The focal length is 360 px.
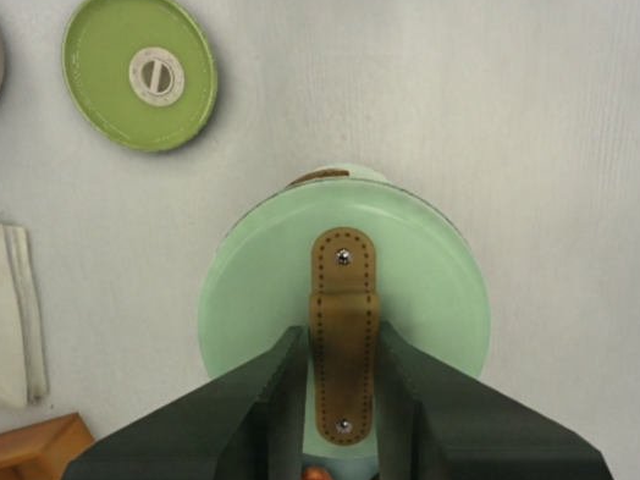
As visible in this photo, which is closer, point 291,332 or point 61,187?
point 291,332

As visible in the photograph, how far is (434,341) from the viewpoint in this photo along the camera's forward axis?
123 millimetres

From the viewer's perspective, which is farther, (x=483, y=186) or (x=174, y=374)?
(x=174, y=374)

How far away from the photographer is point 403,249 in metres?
0.115

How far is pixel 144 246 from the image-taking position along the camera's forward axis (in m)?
0.340

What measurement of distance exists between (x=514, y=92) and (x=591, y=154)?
88mm

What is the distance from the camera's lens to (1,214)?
340 mm

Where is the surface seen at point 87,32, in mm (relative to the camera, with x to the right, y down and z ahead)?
(-175, -157, 284)

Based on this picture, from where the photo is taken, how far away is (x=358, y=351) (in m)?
0.114

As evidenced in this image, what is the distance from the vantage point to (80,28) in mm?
283

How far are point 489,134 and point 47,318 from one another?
1.458ft

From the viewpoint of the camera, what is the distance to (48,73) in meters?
0.305

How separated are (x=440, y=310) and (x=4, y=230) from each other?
1.264ft

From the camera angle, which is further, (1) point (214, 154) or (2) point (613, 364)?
(2) point (613, 364)

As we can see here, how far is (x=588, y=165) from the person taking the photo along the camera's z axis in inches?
11.64

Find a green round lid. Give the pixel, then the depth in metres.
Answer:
(116, 56), 0.288 metres

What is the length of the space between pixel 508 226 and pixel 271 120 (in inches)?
9.03

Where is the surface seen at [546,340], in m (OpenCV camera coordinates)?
(0.226, 0.100, 0.342)
